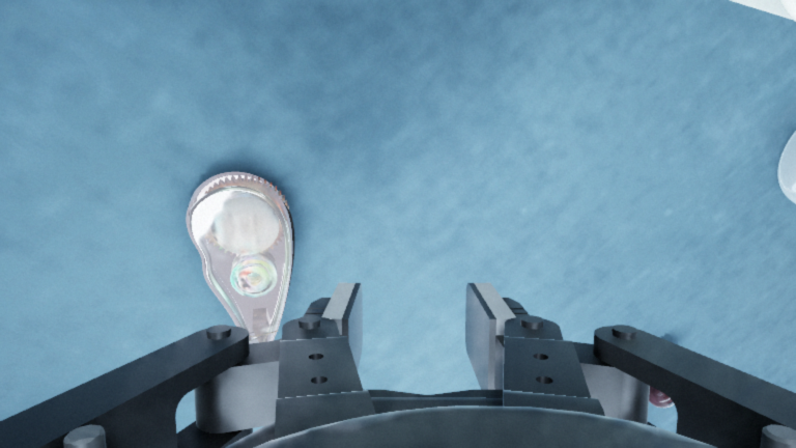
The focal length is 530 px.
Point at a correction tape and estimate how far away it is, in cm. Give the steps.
Location: (230, 231)
Edges: (203, 272), (294, 240)
Size in the image = sqrt((294 - 203)^2 + (272 - 240)^2) = 96 px
Actual size ≈ 3.9 cm
Depth = focal length * actual size / size in the image = 530 * 3.9 / 96 = 21.5 cm
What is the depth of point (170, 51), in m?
0.19
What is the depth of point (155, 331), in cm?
24.4
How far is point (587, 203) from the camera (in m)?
0.26
